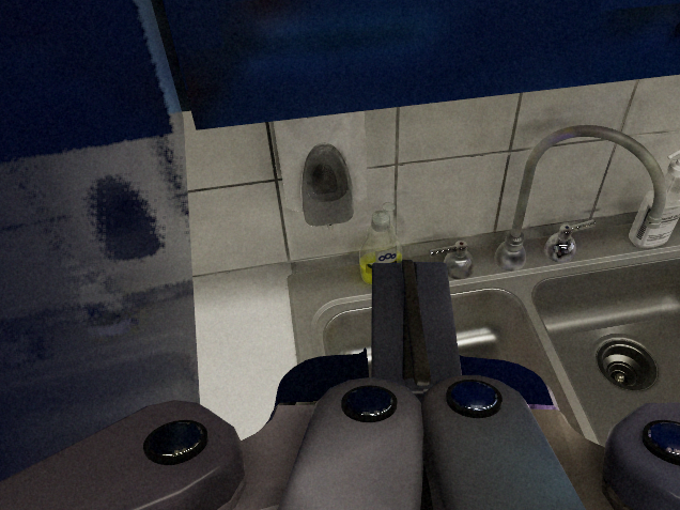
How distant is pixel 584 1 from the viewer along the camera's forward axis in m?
0.455

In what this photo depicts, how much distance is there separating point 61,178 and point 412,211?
3.176ft

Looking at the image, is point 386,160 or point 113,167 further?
point 386,160

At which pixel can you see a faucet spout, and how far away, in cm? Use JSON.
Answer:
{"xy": [568, 134], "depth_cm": 88.8}

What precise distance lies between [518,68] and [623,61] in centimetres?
9.5

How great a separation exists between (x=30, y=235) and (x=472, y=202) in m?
1.032

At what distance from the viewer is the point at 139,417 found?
0.063 meters

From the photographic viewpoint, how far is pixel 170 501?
54 millimetres

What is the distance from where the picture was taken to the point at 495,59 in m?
0.481

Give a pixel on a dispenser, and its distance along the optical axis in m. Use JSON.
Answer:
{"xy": [322, 199], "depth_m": 0.904}

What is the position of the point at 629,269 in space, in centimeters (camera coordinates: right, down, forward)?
(54.9, 2.8, 112.7)

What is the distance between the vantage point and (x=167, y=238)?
0.321 metres

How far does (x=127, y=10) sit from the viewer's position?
12.92 inches

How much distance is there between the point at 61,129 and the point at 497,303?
102.2cm

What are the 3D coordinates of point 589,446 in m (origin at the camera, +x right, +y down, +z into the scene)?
(0.027, 0.021, 0.065)

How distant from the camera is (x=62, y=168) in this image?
173 mm

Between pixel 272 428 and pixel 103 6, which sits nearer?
pixel 272 428

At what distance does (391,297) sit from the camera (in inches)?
3.65

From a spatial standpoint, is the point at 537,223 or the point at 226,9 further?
the point at 537,223
